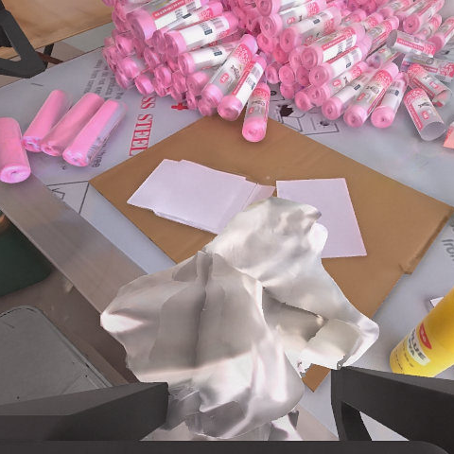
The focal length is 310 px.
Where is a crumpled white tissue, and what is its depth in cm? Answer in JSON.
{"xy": [253, 293], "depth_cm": 10.4}
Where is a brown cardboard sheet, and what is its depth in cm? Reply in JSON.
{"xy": [397, 238], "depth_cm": 31.1}
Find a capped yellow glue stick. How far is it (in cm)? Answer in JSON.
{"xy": [417, 352], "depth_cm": 19.9}
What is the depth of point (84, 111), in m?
0.438
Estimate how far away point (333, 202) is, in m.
0.340
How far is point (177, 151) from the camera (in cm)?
40.4
